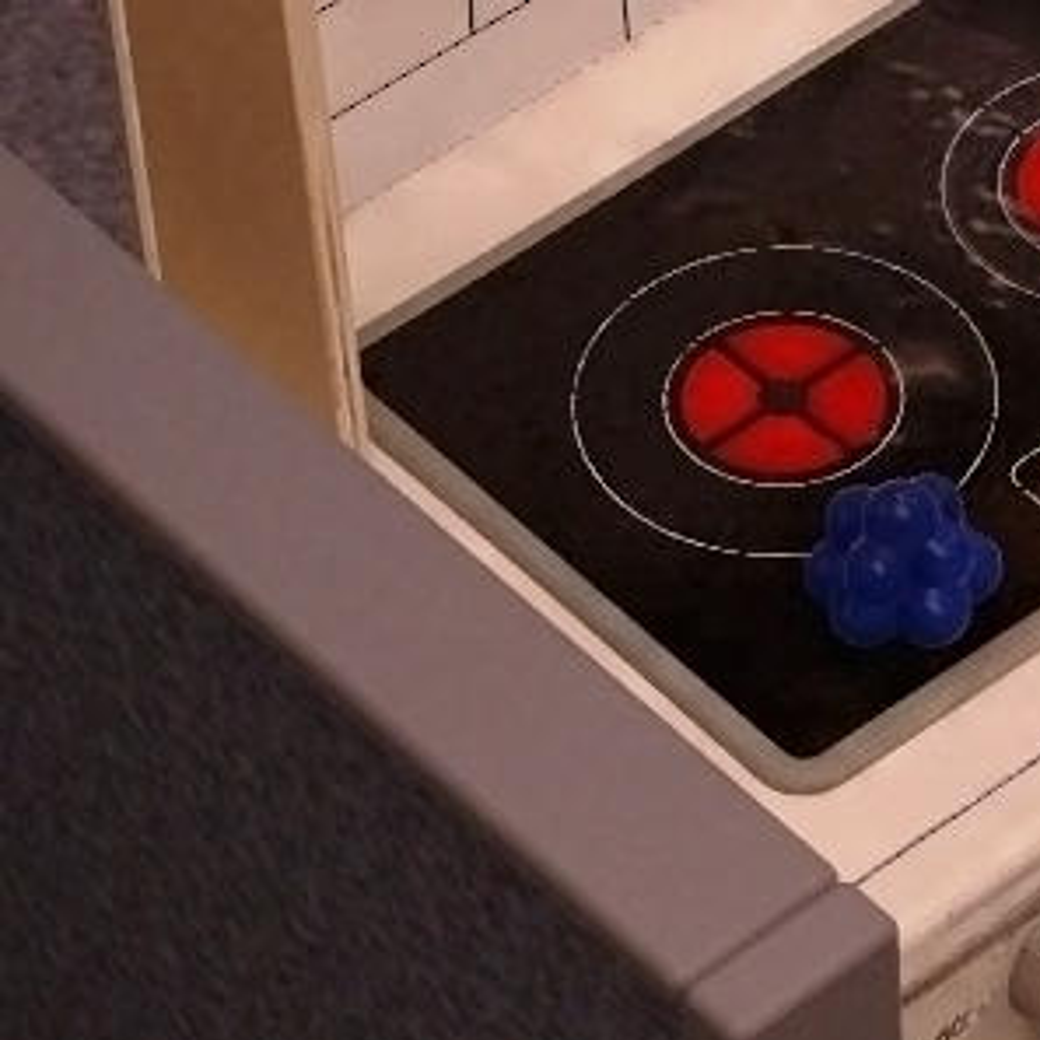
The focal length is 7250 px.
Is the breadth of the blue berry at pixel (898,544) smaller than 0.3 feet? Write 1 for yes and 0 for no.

1

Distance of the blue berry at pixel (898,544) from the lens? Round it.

approx. 6 feet

